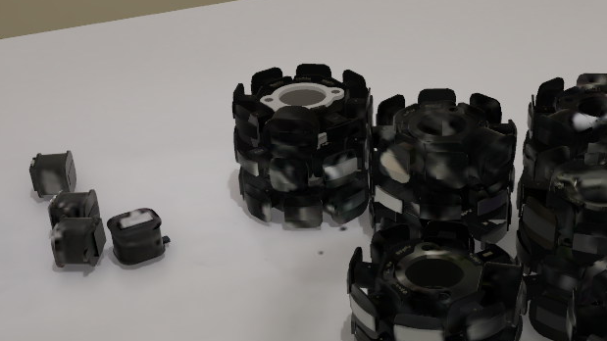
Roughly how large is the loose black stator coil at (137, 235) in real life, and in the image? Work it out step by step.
Actual size ≈ 3.1 cm
Edge pixels: (130, 211), (146, 260)
Apparent size = √((146 − 130)² + (260 − 211)²) = 52 px
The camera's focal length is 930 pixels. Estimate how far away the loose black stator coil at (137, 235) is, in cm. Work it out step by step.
Depth = focal length × actual size ÷ apparent size = 930 × 3.1 ÷ 52 = 55.4 cm
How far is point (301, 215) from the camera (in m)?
0.56
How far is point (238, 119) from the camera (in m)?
0.55
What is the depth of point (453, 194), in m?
0.50
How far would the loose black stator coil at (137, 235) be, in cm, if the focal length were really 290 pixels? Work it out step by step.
Depth = focal length × actual size ÷ apparent size = 290 × 3.1 ÷ 52 = 17.3 cm
